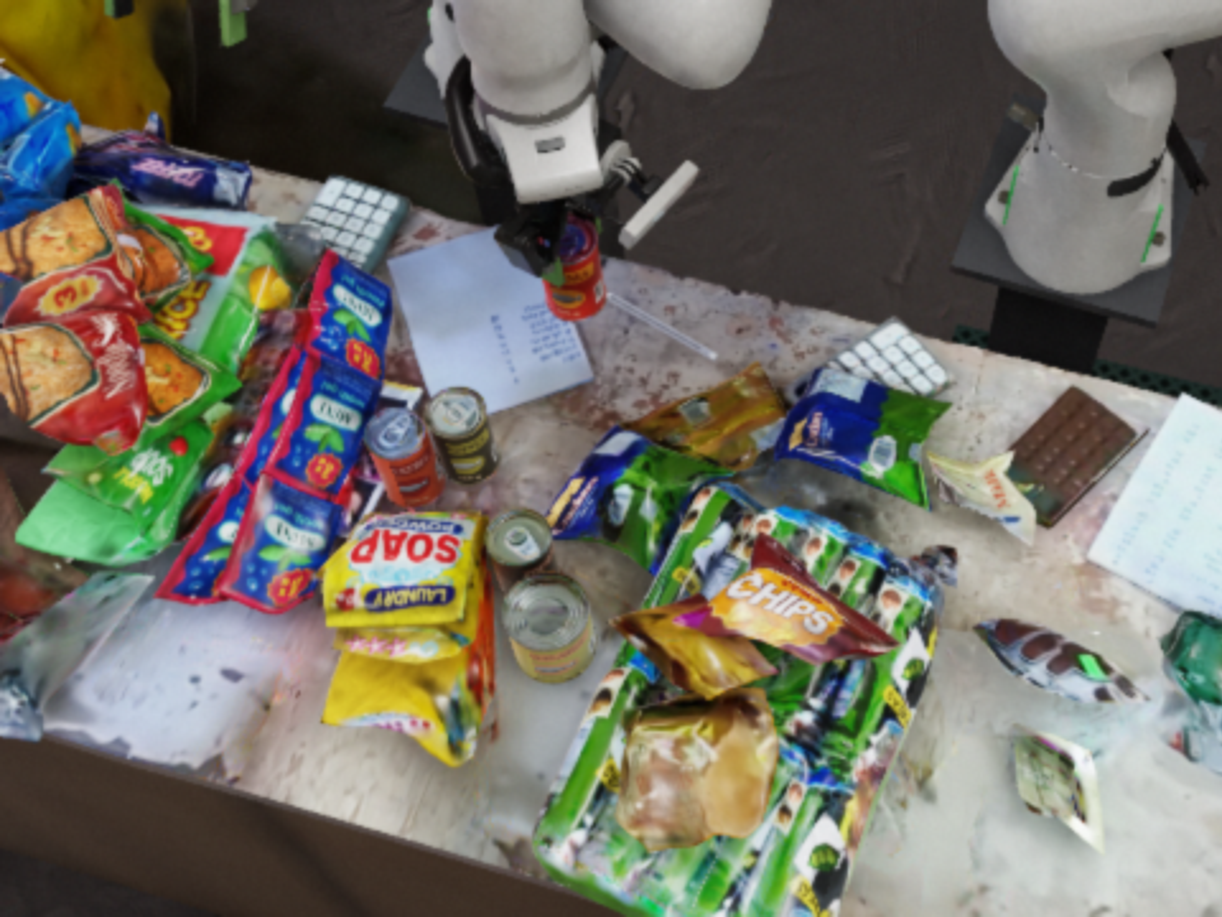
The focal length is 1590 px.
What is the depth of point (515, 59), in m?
1.084
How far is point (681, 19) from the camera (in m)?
1.067
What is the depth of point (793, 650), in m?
1.210
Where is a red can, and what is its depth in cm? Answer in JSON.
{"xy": [589, 281], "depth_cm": 135.9}
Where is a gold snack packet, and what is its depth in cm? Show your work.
Location: (678, 801)
Edges: (618, 780), (775, 758)
Apparent span = √((775 - 618)² + (780 - 758)²) = 159 px
Physical span ≈ 11.8 cm
Distance from the camera = focal length × physical span / apparent span = 1590 × 11.8 / 159 = 118.0 cm
